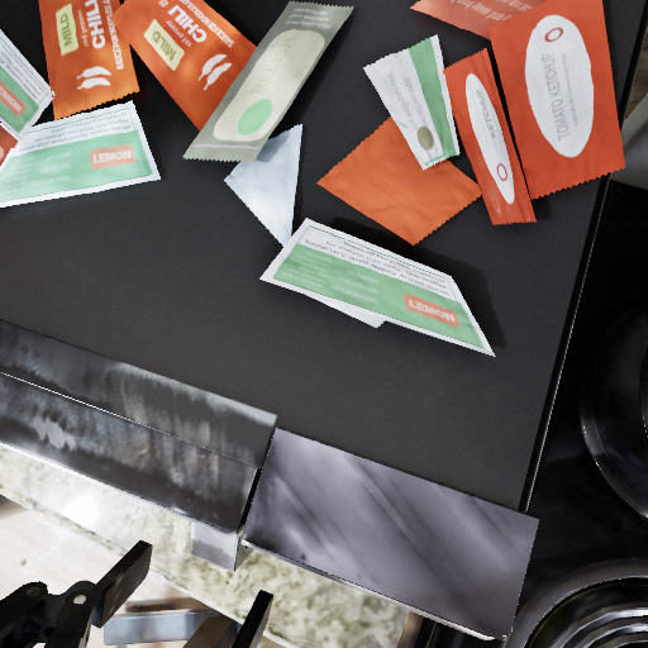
### Is the surface at (x=117, y=152) at a shallower depth than the surface at (x=458, y=517)?
no

### Is the surface at (x=244, y=537) at a shallower depth than the surface at (x=114, y=136)?
yes

### Let me know the depth of the sachet at (x=552, y=114).
6.7 inches

### distance from camera to the surface at (x=295, y=199)?
7.3 inches

